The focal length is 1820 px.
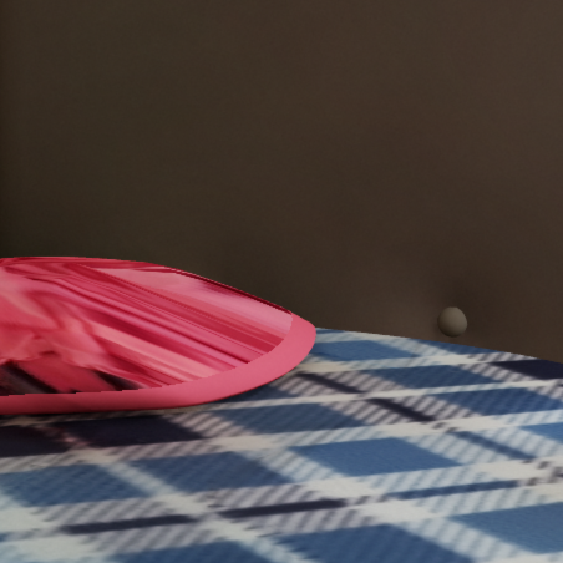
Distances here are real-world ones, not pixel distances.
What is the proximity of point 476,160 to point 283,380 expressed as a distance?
11.01 inches

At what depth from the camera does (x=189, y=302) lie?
827mm

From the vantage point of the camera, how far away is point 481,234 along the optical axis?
41.60 inches

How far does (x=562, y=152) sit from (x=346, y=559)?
533mm

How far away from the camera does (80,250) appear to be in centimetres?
112.4

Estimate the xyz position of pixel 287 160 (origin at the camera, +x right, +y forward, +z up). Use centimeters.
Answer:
(0.3, 108.1, 7.1)

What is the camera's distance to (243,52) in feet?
3.54

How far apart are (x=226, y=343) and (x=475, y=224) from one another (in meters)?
0.30

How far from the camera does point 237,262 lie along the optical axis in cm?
110.2

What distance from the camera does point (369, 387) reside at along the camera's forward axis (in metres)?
0.81

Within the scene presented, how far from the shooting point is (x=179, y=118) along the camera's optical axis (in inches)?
43.13

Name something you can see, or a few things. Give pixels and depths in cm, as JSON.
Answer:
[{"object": "coral pink crumpled garment", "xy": [138, 330], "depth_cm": 75.7}]

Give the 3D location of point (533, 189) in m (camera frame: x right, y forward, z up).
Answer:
(0.145, 1.044, 0.053)

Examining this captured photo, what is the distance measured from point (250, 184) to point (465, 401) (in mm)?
335

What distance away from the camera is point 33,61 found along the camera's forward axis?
111.5cm
